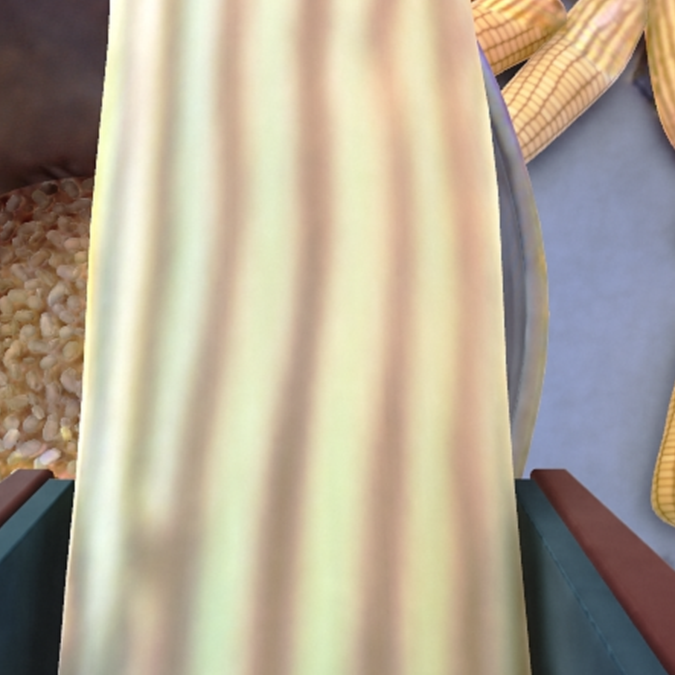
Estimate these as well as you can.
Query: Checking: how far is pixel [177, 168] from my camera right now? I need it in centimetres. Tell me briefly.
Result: Approximately 9.6 cm.
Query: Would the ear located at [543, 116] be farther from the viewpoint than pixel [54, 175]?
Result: yes
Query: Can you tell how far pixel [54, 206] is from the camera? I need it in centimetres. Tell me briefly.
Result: Roughly 44.8 cm from the viewpoint.
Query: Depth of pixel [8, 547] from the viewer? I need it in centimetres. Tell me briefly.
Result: It's about 8.5 cm away.
